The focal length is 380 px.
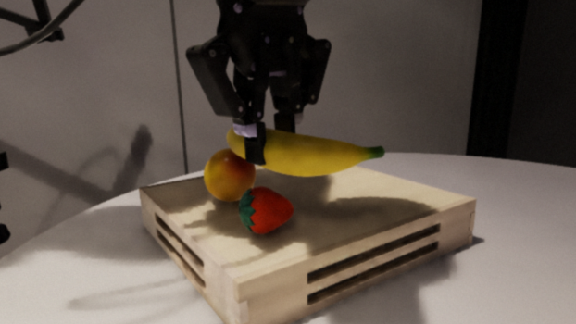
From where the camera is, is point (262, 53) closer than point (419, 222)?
Yes

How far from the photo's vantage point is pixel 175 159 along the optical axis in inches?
53.32

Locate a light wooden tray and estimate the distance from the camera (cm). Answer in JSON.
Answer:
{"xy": [224, 267], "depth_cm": 29.2}

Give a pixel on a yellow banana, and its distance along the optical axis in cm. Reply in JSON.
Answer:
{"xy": [301, 147], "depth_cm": 30.3}

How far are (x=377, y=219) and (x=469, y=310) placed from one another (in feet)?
0.355

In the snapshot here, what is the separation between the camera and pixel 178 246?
383 mm

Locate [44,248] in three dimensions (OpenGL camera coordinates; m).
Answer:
(-0.292, -0.104, -0.443)

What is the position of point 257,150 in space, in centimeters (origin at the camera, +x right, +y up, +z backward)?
(-2.6, 1.0, -32.0)

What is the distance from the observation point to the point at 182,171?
1.365 metres

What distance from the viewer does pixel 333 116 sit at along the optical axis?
1.335 meters

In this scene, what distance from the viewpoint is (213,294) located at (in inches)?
12.51

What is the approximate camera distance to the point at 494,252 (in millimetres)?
429

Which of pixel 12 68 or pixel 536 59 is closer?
pixel 536 59

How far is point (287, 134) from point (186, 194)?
0.667ft

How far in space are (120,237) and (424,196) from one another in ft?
1.222

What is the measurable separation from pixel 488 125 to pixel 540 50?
288 millimetres

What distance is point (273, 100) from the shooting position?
34.7 cm

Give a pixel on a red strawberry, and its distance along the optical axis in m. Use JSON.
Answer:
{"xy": [260, 211], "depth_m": 0.331}

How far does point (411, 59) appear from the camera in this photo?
1299 mm

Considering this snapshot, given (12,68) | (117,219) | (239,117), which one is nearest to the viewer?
(239,117)
